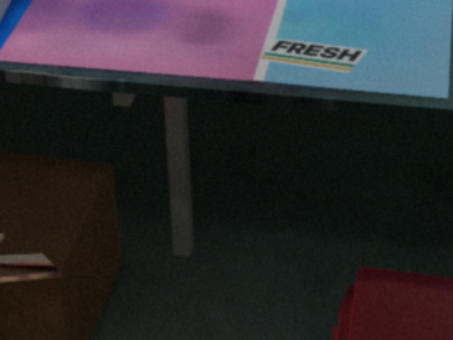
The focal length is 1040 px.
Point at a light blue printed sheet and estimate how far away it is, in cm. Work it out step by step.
Pixel: (360, 26)
Opposite edges: (269, 27), (450, 44)
Apparent size = √((450 - 269)² + (44 - 27)²) = 182 px
Physical size ≈ 30.2 cm
Distance from the camera = focal length × physical size / apparent size = 1040 × 30.2 / 182 = 172.6 cm
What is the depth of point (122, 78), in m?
1.733
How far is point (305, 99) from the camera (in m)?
1.641
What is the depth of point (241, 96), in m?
1.673
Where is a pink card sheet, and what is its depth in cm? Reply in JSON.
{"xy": [160, 29], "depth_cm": 186.0}
